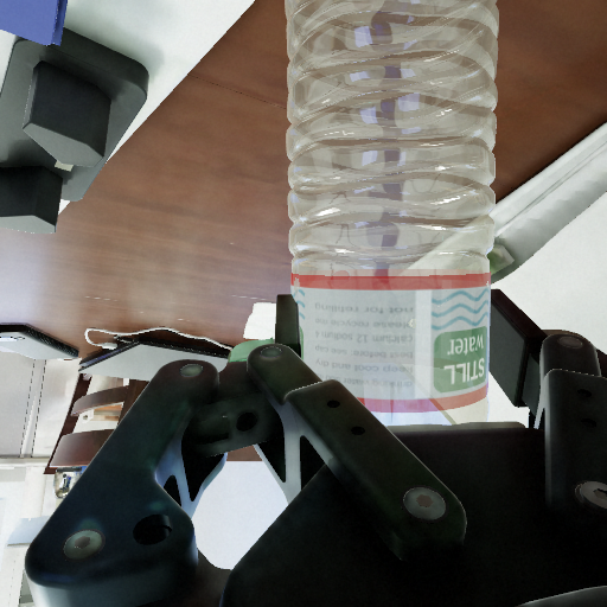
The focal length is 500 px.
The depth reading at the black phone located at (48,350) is 787 mm.
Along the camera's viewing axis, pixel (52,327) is 718 mm out.
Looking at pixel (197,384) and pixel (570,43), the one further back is pixel (570,43).
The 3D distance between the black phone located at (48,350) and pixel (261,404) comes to 775 mm.
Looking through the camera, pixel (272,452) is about 123 mm away.
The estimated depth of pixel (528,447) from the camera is 92 mm.
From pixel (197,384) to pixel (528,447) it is 67 mm.
